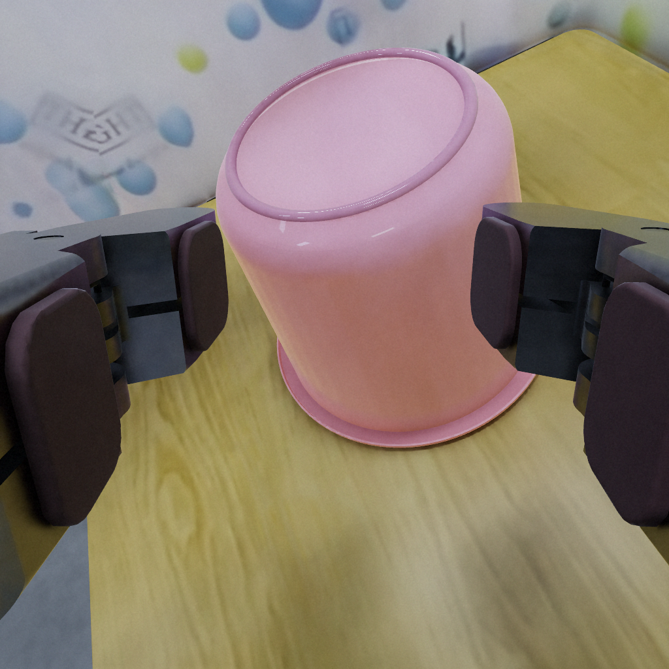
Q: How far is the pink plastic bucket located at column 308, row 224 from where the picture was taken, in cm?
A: Close to 22.5 cm.
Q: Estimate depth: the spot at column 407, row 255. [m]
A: 0.222 m from the camera.
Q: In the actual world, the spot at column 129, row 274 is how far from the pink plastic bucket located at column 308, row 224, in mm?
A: I get 129 mm.
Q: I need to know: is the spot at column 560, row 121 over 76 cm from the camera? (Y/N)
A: N.
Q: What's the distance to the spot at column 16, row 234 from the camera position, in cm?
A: Depth: 9.6 cm.
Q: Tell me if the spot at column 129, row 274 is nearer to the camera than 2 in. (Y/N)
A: N.
